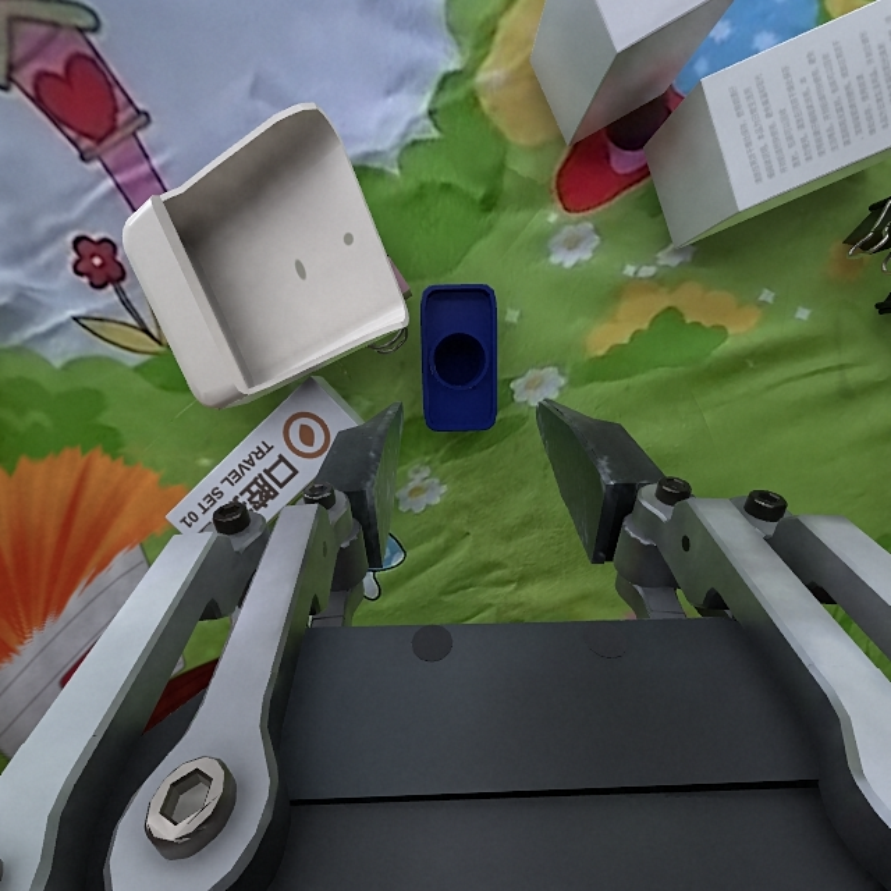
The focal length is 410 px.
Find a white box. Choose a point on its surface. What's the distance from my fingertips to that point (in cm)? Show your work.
Where the fingertips would meet: at (470, 408), depth ~ 13.6 cm
White box: at (766, 148), depth ~ 12.0 cm
Forward = object depth - fingertip depth = 12.0 - 13.6 = -1.6 cm
Right of the fingertips ~ 8.5 cm
Down from the fingertips ~ -7.4 cm
Straight-line distance = sqrt(forward**2 + right**2 + down**2) = sqrt((-1.6)**2 + 8.5**2 + (-7.4)**2) = 11.4 cm
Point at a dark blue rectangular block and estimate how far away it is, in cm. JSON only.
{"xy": [444, 357], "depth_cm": 15.8}
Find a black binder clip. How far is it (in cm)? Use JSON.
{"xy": [876, 240], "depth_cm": 15.1}
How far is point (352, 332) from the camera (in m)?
0.137
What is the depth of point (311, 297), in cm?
14.0
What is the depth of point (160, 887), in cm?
2.5
